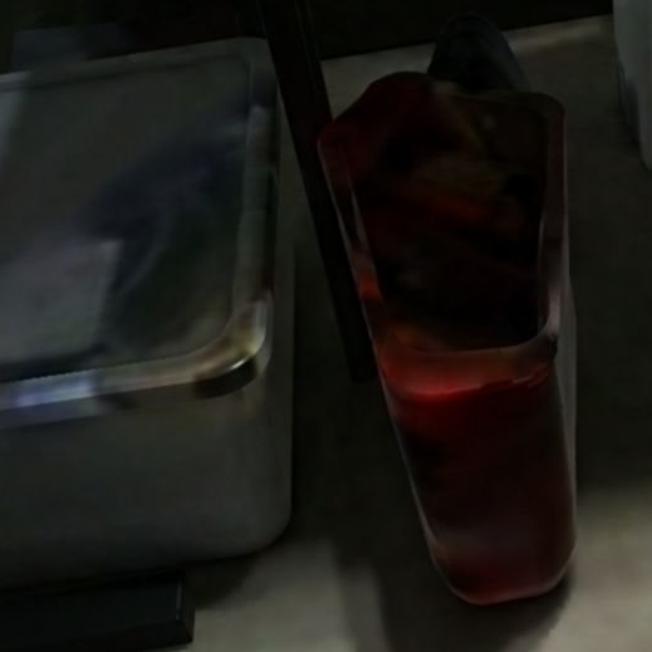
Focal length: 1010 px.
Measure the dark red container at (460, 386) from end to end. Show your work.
True size ≈ 47.3 cm
Edges: (438, 77), (467, 600)
Size in pixels = sqrt((467 - 438)^2 + (600 - 77)^2) = 524 px
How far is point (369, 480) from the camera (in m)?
1.004
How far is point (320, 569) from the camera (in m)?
0.933
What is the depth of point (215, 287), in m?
0.834
